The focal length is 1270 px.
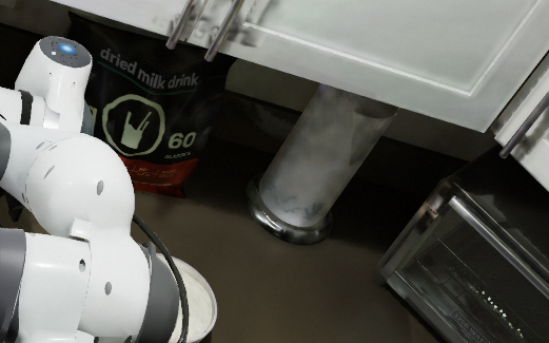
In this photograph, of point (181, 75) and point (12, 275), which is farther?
point (181, 75)

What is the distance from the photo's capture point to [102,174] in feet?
4.156

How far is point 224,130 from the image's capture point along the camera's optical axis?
2.266m

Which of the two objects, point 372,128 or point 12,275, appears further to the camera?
point 372,128

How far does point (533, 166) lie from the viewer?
1823 mm

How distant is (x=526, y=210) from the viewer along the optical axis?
80.88 inches

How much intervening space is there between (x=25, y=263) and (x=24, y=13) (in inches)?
37.70

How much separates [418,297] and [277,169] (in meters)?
0.321

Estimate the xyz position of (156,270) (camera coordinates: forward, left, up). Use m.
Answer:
(1.259, 0.117, -0.098)

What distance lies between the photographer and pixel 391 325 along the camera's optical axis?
214.7 centimetres

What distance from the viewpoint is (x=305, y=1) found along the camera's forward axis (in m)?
1.670

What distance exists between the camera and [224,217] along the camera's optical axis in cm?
215.2

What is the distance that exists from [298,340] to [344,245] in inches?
9.99

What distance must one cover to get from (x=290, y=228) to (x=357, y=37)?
0.545 m

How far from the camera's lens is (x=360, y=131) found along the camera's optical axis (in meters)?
2.013

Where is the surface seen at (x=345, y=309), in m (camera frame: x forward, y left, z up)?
(2.126, -0.118, -0.231)
